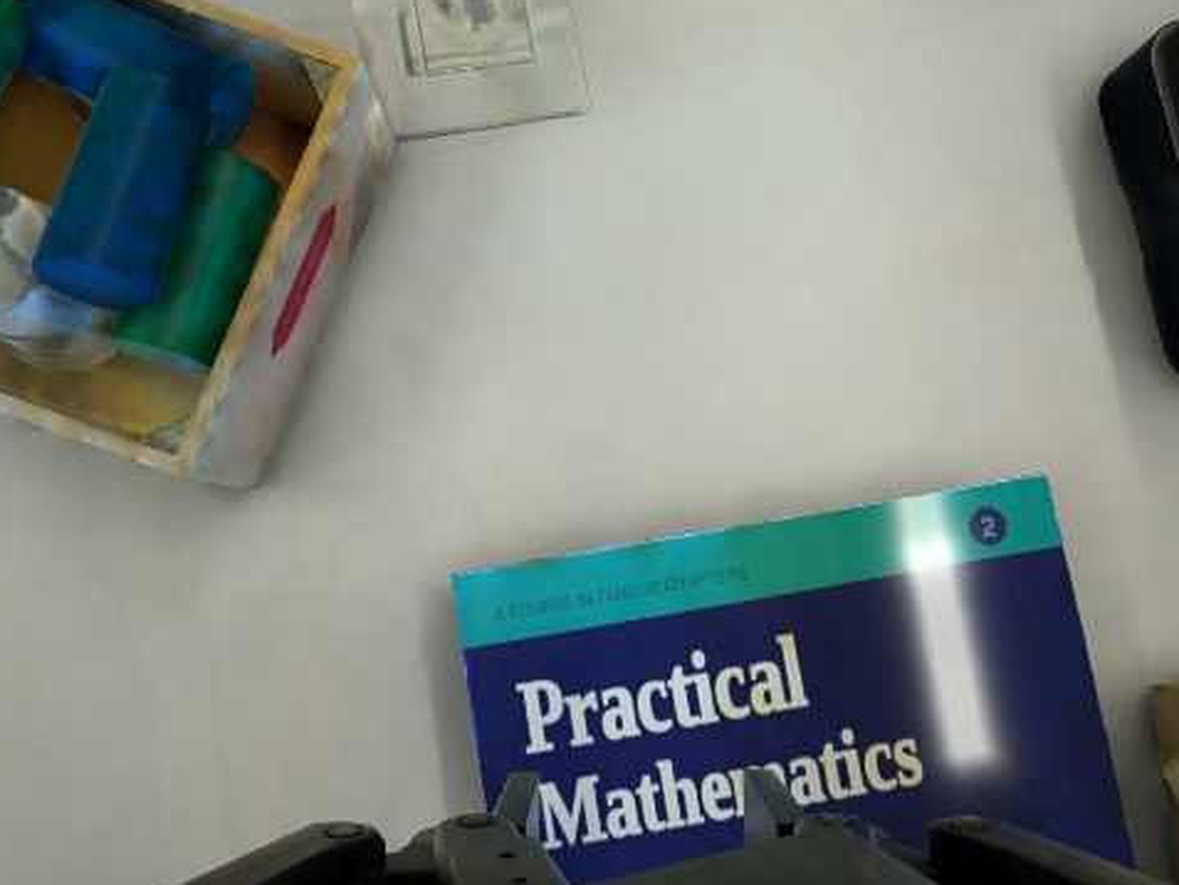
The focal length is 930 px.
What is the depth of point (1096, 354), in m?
0.336
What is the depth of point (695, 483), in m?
0.323
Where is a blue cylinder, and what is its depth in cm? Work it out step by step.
Pixel: (105, 228)
Edge pixels: (84, 303), (173, 79)
Size in pixels = sqrt((173 - 84)^2 + (303 - 79)^2) = 241 px
Real size ≈ 6.6 cm
Distance = focal length * real size / size in pixels = 930 * 6.6 / 241 = 25.5 cm
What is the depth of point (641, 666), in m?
0.268
